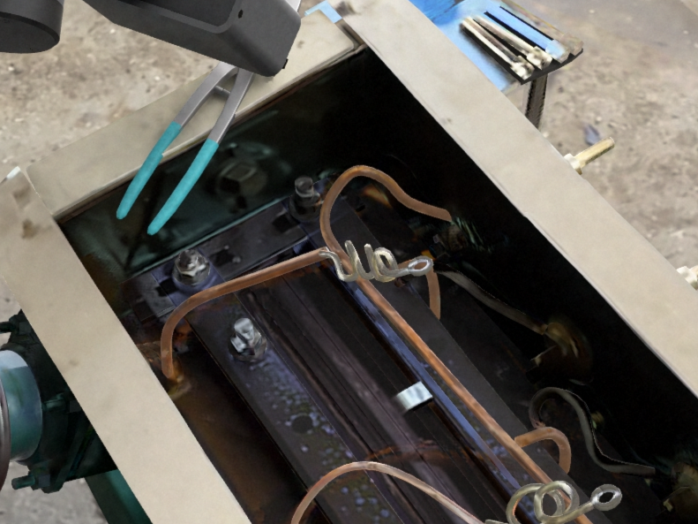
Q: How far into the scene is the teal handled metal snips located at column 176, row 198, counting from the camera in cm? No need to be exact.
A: Roughly 88 cm from the viewpoint.
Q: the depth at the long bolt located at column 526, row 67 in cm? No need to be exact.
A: Estimated at 153 cm.
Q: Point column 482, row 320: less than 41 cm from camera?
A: Nope
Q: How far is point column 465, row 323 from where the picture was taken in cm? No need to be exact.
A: About 99 cm.
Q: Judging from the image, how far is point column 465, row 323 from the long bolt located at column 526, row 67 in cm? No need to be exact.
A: About 62 cm, straight-line.
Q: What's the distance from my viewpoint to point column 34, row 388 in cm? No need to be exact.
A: Looks like 87 cm.
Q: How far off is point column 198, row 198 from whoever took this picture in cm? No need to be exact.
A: Maybe 96 cm.
